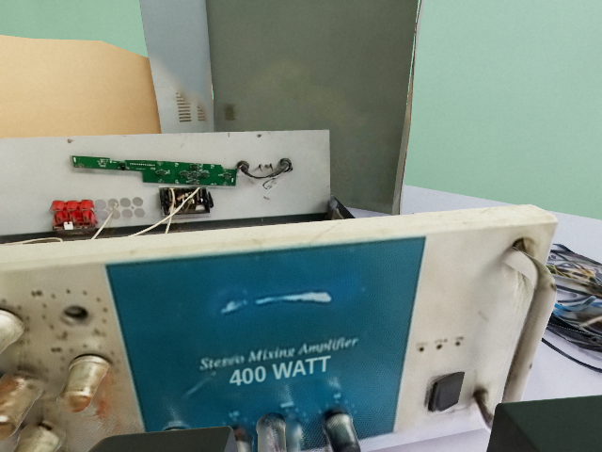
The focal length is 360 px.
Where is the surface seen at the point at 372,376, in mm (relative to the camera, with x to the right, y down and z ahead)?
(37, 77, 184)

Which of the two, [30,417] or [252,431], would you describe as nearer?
[30,417]

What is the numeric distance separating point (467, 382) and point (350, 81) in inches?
18.44

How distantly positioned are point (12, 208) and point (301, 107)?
0.433 m

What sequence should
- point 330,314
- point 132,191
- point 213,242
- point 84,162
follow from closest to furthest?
1. point 213,242
2. point 330,314
3. point 84,162
4. point 132,191

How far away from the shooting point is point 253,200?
1.637 feet

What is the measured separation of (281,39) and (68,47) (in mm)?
313

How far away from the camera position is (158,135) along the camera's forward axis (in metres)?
0.450

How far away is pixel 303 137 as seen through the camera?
0.488 metres

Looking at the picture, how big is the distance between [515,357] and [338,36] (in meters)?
0.510

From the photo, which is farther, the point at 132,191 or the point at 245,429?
the point at 132,191

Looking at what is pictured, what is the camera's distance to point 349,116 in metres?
0.569

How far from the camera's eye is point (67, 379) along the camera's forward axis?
0.135 meters

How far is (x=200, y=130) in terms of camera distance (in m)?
0.699

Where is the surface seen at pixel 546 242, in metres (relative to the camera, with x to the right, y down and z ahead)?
(0.119, 0.008, 0.174)

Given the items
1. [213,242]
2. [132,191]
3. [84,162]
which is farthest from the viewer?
[132,191]

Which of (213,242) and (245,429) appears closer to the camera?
(213,242)

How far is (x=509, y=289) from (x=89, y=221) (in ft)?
1.509

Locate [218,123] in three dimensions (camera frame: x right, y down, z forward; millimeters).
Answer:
(-165, -205, 716)

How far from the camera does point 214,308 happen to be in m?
0.149

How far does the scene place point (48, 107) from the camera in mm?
496

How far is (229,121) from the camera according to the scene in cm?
69.6

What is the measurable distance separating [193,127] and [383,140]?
36.3 centimetres
